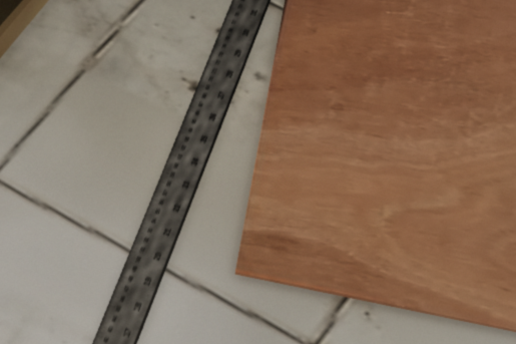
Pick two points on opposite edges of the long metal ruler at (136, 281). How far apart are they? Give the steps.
Real size ≈ 3.2 cm
Edges: (120, 275), (157, 290)
Apparent size = √((157 - 120)² + (290 - 275)²) = 40 px
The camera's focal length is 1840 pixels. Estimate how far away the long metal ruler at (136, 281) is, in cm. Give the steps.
Distance = focal length · real size / apparent size = 1840 · 3.2 / 40 = 147.2 cm
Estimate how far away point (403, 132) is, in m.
1.56
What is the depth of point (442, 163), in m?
1.53
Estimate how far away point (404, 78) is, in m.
1.59
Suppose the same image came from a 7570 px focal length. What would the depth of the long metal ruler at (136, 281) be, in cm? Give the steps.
Distance = focal length · real size / apparent size = 7570 · 3.2 / 40 = 605.6 cm
